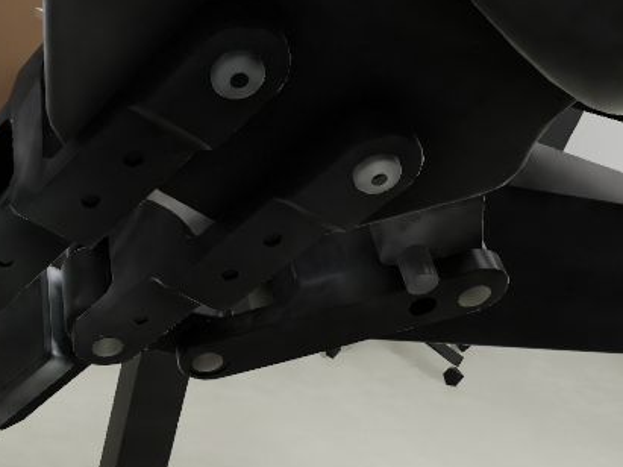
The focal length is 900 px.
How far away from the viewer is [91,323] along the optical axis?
143 mm

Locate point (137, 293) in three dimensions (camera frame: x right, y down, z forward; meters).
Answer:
(-0.028, 0.010, 0.139)

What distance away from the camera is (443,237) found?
0.154m

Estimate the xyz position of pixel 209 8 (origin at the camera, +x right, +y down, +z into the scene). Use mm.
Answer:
(-12, -26, 104)

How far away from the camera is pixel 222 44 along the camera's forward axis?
0.102 meters

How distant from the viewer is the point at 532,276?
615 millimetres

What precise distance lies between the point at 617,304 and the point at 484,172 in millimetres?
562

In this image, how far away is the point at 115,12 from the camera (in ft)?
0.339

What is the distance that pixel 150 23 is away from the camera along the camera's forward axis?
4.15 inches

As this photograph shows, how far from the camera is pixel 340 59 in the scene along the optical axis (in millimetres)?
116

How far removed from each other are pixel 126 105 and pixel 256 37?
0.018 metres

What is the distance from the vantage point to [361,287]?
0.155 m

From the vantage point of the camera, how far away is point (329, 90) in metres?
0.119

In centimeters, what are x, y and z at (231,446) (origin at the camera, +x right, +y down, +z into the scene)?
(-17.8, 46.7, 193.0)
